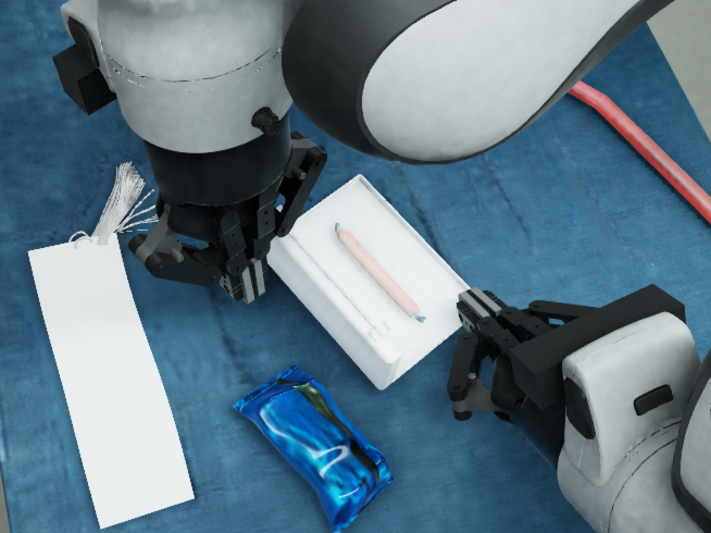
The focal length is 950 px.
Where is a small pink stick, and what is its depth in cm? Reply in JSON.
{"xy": [341, 237], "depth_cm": 71.6}
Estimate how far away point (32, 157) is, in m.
0.750
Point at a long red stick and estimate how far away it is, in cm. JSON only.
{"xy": [631, 131], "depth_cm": 76.7}
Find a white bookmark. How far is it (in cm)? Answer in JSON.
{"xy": [115, 379], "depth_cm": 67.4}
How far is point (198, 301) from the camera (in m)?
0.703
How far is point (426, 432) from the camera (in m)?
0.667
